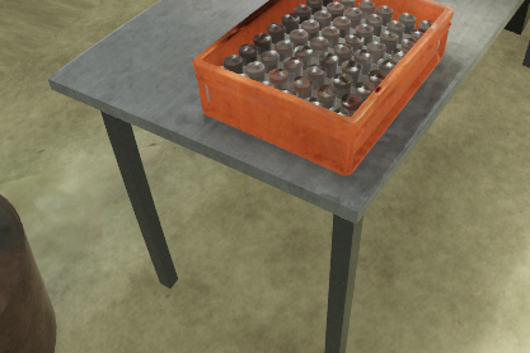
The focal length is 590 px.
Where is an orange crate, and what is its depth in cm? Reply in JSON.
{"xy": [308, 122], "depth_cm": 88.0}
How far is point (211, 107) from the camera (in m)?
1.01
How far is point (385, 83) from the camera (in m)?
0.89
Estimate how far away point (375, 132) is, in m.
0.97
